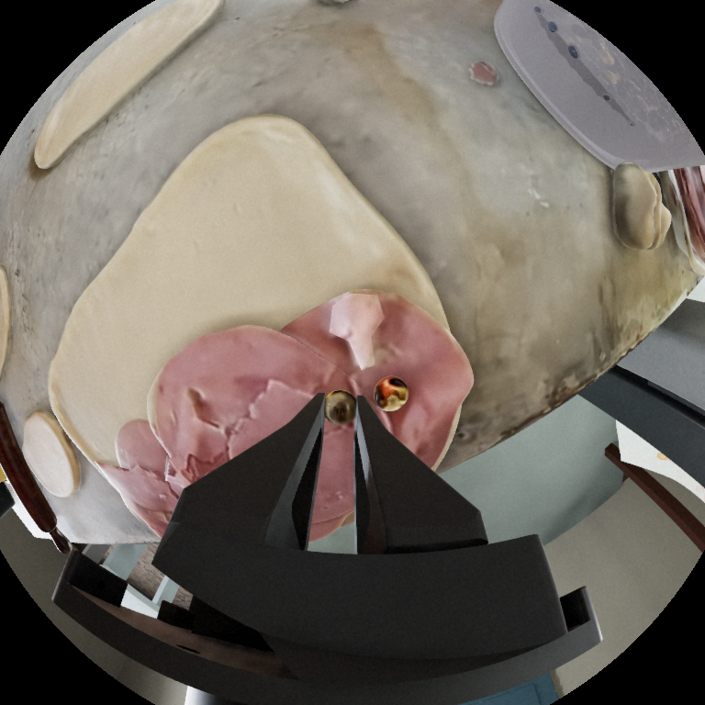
(1) Depth of the small ham scrap at (484, 74) from the viewer?
A) 0.169 m B) 0.095 m
Solution: B
(2) Quick one: the point at (169, 475) or the olive slice at (338, 399), which is farther out from the camera?
A) the olive slice at (338, 399) B) the point at (169, 475)
Solution: B
(3) Which is nearer in depth, the point at (421, 374) or the point at (416, 462)?
A) the point at (416, 462) B) the point at (421, 374)
Solution: A
(4) How much further away from here is the point at (192, 275) than the point at (194, 575)?
A) 0.101 m B) 0.189 m
Solution: A
(5) distance from camera to the large dough sheet at (213, 253)?
A) 0.728 m B) 0.228 m C) 0.127 m D) 0.407 m
Solution: C
(6) How far apart are the large dough sheet at (213, 253) and the point at (169, 475) in real space, point to point?
A) 0.036 m B) 0.060 m C) 0.098 m D) 0.160 m
Solution: D
